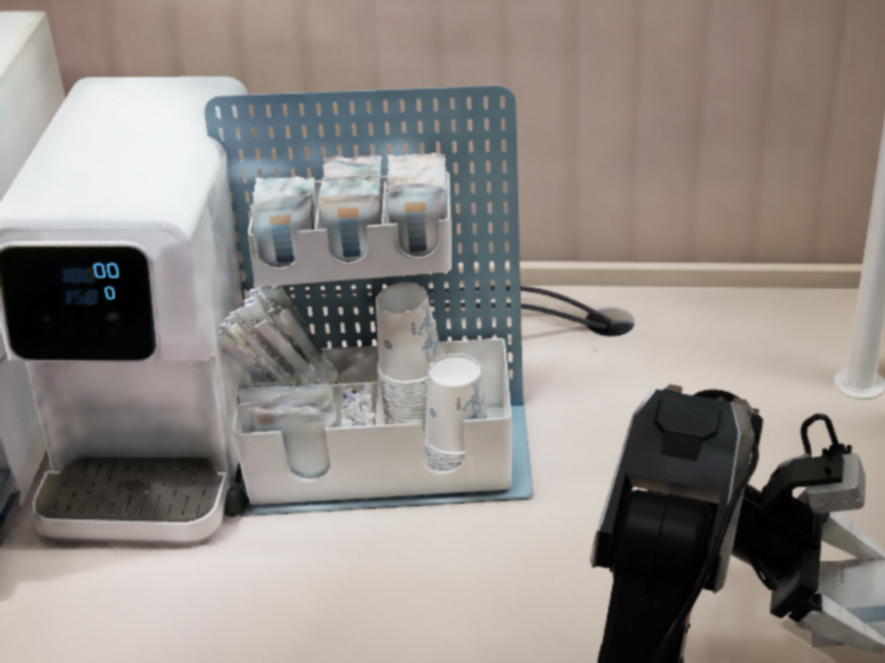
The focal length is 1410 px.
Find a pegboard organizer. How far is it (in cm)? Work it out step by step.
Location: (402, 480)
Edge pixels: (358, 90), (383, 508)
Size in pixels = √((383 − 358)² + (508 − 90)²) = 419 px
True size ≈ 43.1 cm
Depth = focal length × true size ÷ size in pixels = 1410 × 43.1 ÷ 419 = 145.0 cm
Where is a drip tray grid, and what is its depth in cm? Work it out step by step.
Location: (166, 492)
Edge pixels: (40, 489), (218, 489)
Size in pixels = 218 − 40 = 178 px
True size ≈ 18.4 cm
Depth = focal length × true size ÷ size in pixels = 1410 × 18.4 ÷ 178 = 145.8 cm
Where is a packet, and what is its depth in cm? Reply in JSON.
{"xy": [278, 240], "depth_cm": 131.7}
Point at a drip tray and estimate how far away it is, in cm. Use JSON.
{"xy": [60, 530], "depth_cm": 141.7}
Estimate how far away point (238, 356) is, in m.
1.412
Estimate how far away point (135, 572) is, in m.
1.394
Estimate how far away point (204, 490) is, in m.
1.479
